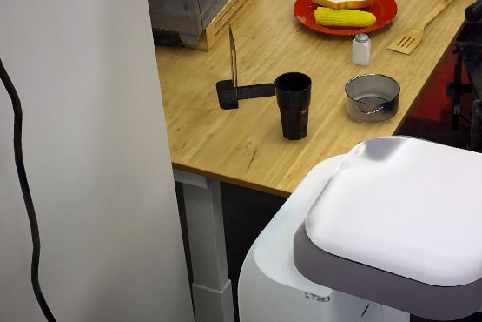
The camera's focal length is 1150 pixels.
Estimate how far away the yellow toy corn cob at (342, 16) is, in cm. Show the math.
Real span ~ 14.9 cm
Edges: (314, 15), (375, 19)
Span in the image = sqrt((375 - 314)**2 + (19 - 15)**2) = 61 px
Distance from the camera = focal length * real span / span in the image = 1150 * 14.9 / 61 = 280.9 cm
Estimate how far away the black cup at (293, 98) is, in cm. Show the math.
Real span ~ 14.3 cm
Edges: (293, 72), (293, 140)
Span in the image = 140 - 72 = 68 px
Distance from the camera = focal length * real span / span in the image = 1150 * 14.3 / 68 = 241.8 cm
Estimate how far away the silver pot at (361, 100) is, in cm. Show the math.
Real span ~ 11.2 cm
Edges: (346, 98), (398, 98)
Span in the image = 398 - 346 = 52 px
Distance from the camera = focal length * real span / span in the image = 1150 * 11.2 / 52 = 247.7 cm
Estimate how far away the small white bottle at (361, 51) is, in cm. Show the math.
Real span ~ 7.6 cm
Edges: (361, 33), (361, 65)
Span in the image = 65 - 33 = 32 px
Distance from the camera = focal length * real span / span in the image = 1150 * 7.6 / 32 = 273.1 cm
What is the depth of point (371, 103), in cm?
243.6
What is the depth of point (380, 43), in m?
2.744
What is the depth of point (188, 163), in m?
2.376
